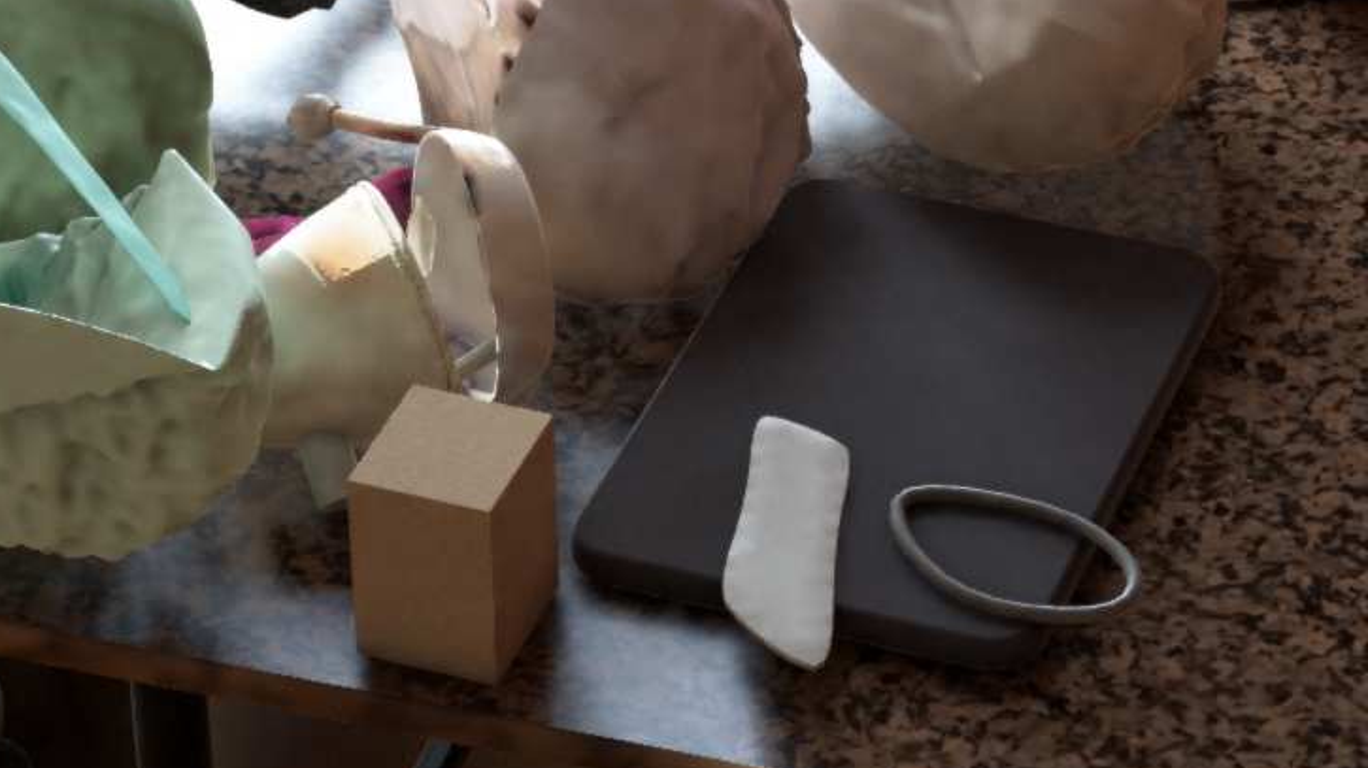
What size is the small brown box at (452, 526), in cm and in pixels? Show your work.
Actual size ≈ 13.0 cm
Endpoints: (448, 392), (458, 677)
Size in the image = √((458 − 448)² + (677 − 392)²) = 285 px
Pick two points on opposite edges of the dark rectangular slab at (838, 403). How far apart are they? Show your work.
Actual size ≈ 23.2 cm
Endpoints: (672, 366), (1135, 471)
Size in the image = √((1135 − 672)² + (471 − 366)²) = 475 px
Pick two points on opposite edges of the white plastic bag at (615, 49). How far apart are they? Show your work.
Actual size ≈ 20.2 cm
Endpoints: (407, 53), (801, 47)
Size in the image = √((801 − 407)² + (53 − 47)²) = 394 px
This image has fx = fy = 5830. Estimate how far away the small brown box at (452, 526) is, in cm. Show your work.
Distance from the camera = focal length × actual size / size in the image = 5830 × 13.0 / 285 = 265.9 cm
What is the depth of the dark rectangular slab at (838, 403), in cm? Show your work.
Distance from the camera = focal length × actual size / size in the image = 5830 × 23.2 / 475 = 284.7 cm
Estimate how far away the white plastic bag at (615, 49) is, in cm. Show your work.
Distance from the camera = focal length × actual size / size in the image = 5830 × 20.2 / 394 = 298.9 cm
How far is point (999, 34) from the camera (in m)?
2.87
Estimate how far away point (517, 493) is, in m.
2.63
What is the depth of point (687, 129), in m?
2.84
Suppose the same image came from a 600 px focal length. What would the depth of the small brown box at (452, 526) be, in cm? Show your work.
Distance from the camera = focal length × actual size / size in the image = 600 × 13.0 / 285 = 27.4 cm
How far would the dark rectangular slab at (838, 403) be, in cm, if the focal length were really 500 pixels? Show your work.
Distance from the camera = focal length × actual size / size in the image = 500 × 23.2 / 475 = 24.4 cm
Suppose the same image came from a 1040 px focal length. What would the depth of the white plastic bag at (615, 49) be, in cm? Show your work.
Distance from the camera = focal length × actual size / size in the image = 1040 × 20.2 / 394 = 53.3 cm
